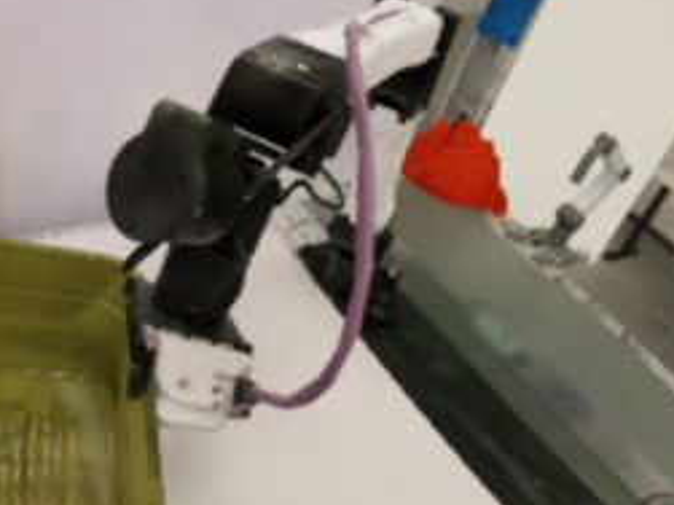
The camera is separated from point (x=334, y=79) by 12.2 inches.
From the viewpoint of this photo, the orange-red crumpled cloth at pixel (x=452, y=154) is 46.1 inches away.
Seen from the camera, point (x=44, y=25) lies at a depth of 23.5 inches.
Checking point (x=89, y=73) against point (x=441, y=275), the farther from the camera turns out to be point (x=441, y=275).
Of point (x=557, y=441) and point (x=240, y=87), the more remote from the camera is point (x=557, y=441).
The distance of point (x=44, y=25) from the orange-red crumpled cloth at pixel (x=452, y=154) is about 35.2 inches.
Point (x=189, y=22) lies at roughly 28.4 inches from the camera.
